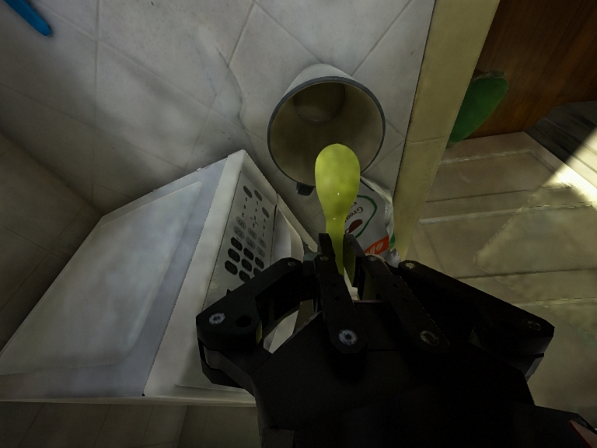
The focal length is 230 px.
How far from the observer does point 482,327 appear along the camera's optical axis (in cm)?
8.6

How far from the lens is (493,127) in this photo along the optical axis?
1.21 metres

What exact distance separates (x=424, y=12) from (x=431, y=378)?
0.28 meters

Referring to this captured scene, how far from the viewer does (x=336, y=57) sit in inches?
8.91

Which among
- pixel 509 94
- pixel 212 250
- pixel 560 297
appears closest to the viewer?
pixel 212 250

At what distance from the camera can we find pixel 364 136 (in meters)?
0.21

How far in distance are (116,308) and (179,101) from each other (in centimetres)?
22.2

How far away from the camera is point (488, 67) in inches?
39.44

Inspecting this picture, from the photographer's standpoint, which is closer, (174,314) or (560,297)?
(174,314)

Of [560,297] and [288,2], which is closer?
[288,2]

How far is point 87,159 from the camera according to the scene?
1.040 ft

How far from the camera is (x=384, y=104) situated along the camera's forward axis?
261 millimetres

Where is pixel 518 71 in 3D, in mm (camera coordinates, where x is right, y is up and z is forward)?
(988, 681, 1015)

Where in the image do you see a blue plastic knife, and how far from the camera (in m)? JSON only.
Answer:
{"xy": [27, 13], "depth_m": 0.199}

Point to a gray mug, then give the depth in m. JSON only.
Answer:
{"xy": [330, 105], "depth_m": 0.255}

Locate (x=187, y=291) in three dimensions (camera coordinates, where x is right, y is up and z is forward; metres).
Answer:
(-0.082, -0.050, 0.167)

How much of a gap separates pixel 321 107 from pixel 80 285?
0.33m

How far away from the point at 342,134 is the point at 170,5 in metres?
0.19

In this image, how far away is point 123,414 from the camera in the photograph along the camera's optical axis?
15.70 inches
